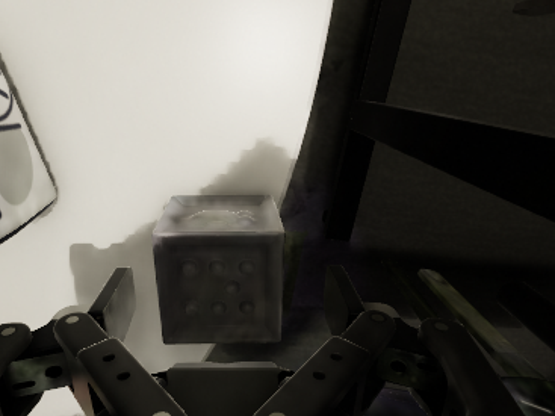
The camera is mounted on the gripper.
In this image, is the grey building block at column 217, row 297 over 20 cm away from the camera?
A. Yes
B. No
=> B. No
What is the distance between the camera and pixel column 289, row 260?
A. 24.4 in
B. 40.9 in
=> B. 40.9 in
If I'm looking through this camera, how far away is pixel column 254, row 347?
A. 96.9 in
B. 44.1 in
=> B. 44.1 in
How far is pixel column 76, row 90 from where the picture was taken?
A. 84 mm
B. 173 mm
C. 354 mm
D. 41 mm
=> B. 173 mm
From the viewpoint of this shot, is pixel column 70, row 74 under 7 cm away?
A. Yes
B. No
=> B. No
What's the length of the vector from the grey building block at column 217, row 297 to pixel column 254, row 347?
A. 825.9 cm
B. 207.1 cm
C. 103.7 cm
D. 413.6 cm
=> C. 103.7 cm
